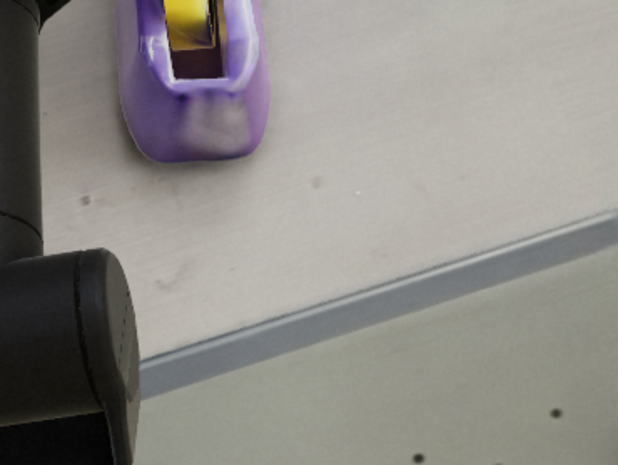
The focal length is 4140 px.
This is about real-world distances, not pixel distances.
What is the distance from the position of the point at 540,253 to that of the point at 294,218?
0.14m

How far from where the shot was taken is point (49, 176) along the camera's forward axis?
236.7cm

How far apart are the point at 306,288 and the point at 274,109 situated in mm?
109

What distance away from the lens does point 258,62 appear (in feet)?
7.53

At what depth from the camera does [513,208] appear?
2.37 m

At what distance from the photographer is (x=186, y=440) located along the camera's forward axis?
232.0cm

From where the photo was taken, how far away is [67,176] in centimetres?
236.8

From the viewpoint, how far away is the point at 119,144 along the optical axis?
2.38m

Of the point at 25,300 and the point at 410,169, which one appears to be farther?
the point at 410,169

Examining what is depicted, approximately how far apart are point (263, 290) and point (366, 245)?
0.07 m

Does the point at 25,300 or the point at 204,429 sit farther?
the point at 204,429

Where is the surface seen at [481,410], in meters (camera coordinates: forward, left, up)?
(2.330, -0.097, -0.100)

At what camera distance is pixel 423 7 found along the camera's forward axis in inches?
94.74

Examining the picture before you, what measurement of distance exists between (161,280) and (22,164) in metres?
0.42

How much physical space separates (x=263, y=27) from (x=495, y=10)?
0.448ft

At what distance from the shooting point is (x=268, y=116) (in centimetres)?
238.3

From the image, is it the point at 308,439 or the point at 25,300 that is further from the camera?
the point at 308,439

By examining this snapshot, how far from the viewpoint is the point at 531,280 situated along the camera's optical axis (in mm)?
2355

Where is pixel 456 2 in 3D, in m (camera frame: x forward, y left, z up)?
(2.408, -0.086, 0.134)

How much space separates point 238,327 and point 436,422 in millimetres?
125

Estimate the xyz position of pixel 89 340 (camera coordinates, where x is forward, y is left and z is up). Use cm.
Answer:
(187.0, 9.9, -4.9)
